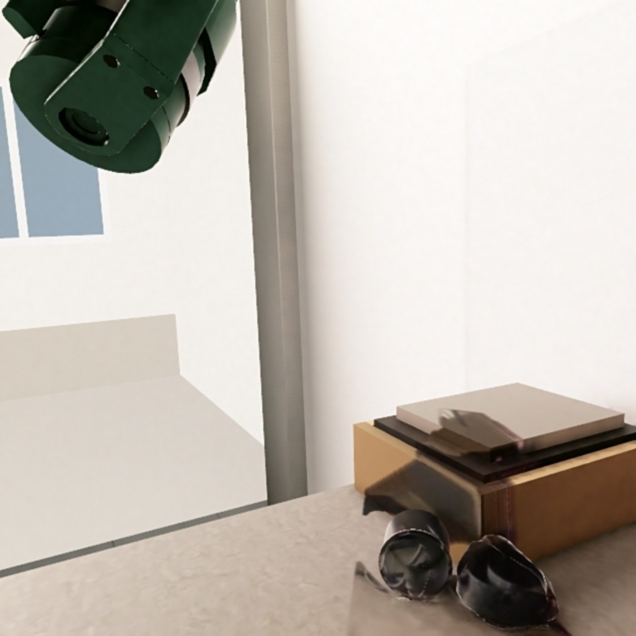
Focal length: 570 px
Between the spot at pixel (133,60) and the short black cylinder located at (428,573), the object deeper in the scene is the short black cylinder located at (428,573).
The estimated depth of the spot at pixel (382,92) from the camera is one hundred twenty-six centimetres.
Between the spot at pixel (506,536) and the spot at pixel (575,633), the one that comes first in depth is the spot at pixel (575,633).
The distance between the lens and the spot at pixel (188,9) is twenty-two centimetres.
The spot at pixel (322,598) lies at roughly fifty-three centimetres from the camera.
The spot at pixel (382,92) and the short black cylinder located at (428,573) are one hundred three centimetres apart.
Along the camera's viewing axis, the spot at pixel (408,599) is fifty-two centimetres out.
The spot at pixel (133,60) and the spot at pixel (408,599) sit about fifty centimetres from each other.
